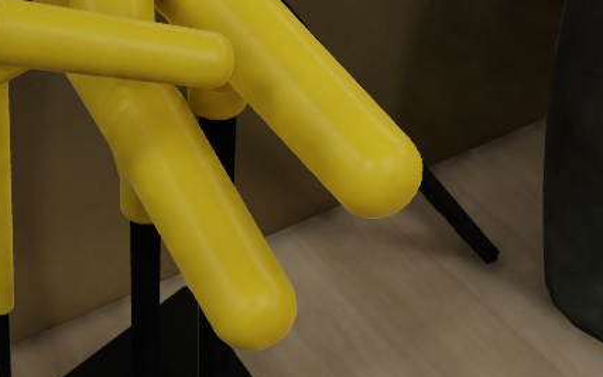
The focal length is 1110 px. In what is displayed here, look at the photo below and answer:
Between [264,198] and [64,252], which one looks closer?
[64,252]

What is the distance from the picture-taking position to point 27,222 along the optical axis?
39.7 centimetres

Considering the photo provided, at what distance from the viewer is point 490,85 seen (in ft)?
1.725

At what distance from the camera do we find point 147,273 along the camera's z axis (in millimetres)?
279

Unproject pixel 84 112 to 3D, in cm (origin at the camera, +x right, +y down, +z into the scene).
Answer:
(-7.5, -2.6, 38.3)

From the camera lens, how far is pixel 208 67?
0.194 m

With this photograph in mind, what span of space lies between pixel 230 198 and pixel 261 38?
0.033m

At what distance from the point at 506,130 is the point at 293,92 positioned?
1.179ft

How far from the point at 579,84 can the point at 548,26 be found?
0.475 feet

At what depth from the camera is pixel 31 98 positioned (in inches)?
14.39

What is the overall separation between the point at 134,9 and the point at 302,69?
0.128ft

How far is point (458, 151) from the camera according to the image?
1.781 ft

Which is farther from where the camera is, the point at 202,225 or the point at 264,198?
the point at 264,198

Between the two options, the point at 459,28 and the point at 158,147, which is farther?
the point at 459,28

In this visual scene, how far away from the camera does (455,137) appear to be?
53.4cm

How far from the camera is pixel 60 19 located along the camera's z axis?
0.614ft

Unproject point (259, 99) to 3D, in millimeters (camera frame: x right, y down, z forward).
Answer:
(-8, -18, 221)

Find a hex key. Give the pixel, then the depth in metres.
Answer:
(209, 213), 0.222 metres
